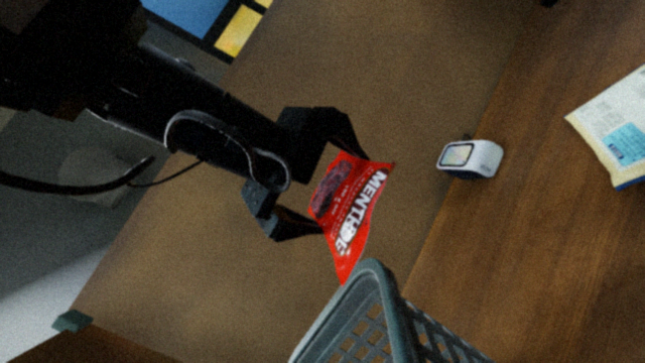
Of the two, the red candy bag at 331,206 and the grey plastic basket at 368,292, the one nearest the camera is the red candy bag.
Looking through the camera, the spot at 216,227 is about 590 mm away.
The spot at 513,22 appears at a camera distance of 753 mm.
The spot at 242,66 has a depth from the camera of 632 mm.
The scene depth at the spot at 500,40 is 741 mm.
